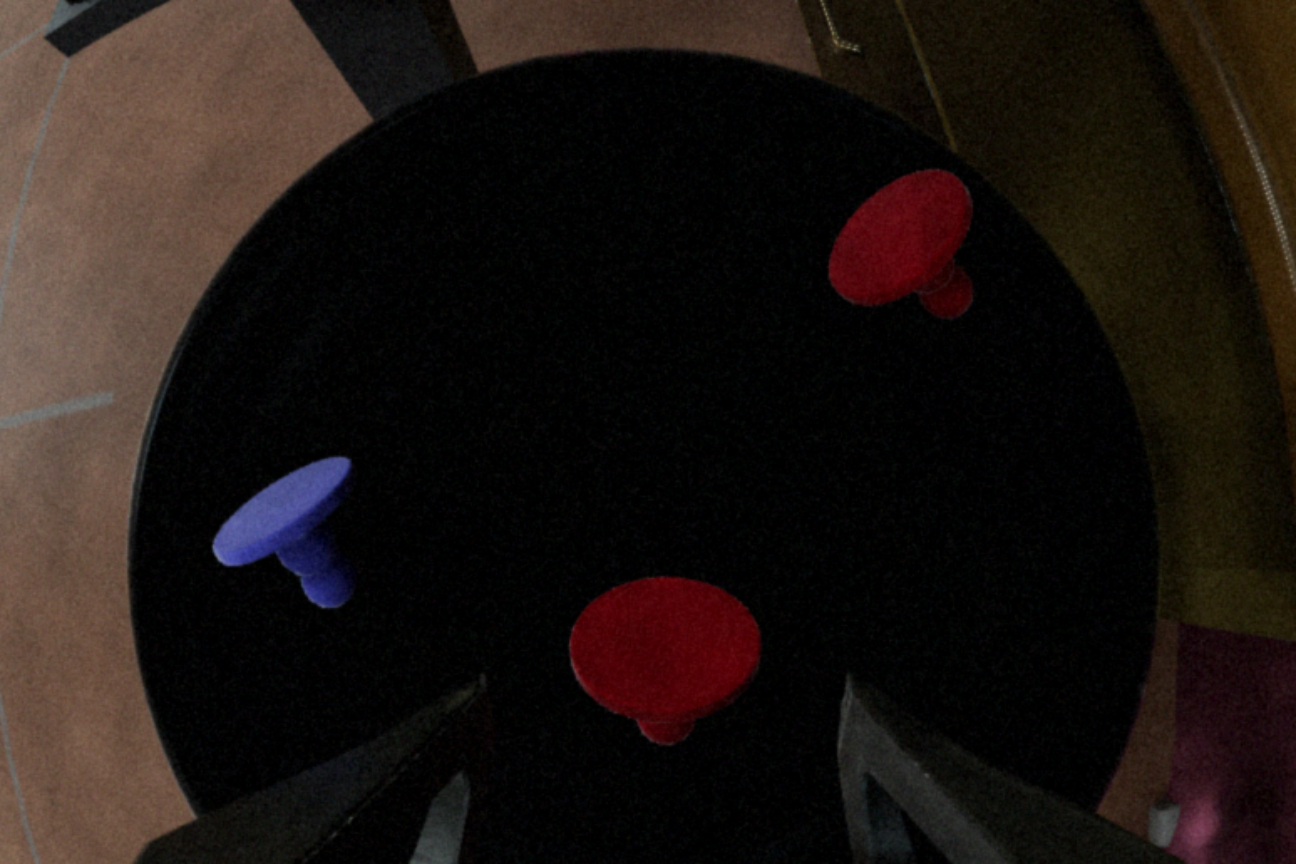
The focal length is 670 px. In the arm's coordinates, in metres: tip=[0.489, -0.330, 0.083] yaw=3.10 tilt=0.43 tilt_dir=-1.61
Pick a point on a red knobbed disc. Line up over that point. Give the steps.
Red knobbed disc: at (678, 637)
Spot straight below the gripper: (664, 705)
Gap right in the image ≈ 0.003 m
Gap up in the image ≈ 0.011 m
Image right, in the arm's axes = (cos(yaw), sin(yaw)) = (cos(3.10), sin(3.10)) = (-0.999, 0.042)
Image up, in the arm's axes = (-sin(yaw), cos(yaw)) = (-0.042, -0.999)
Move = gap right · image right + gap up · image up = 0.003 · (-0.999, 0.042) + 0.011 · (-0.042, -0.999) = (-0.003, -0.011) m
Goal = tip + move = (0.489, -0.330) + (-0.003, -0.011) = (0.486, -0.341) m
Distance to move = √((-0.003)² + (-0.011)²) = 0.011 m
Already lined up (within 0.02 m)? 0.011 < 0.02, so yes
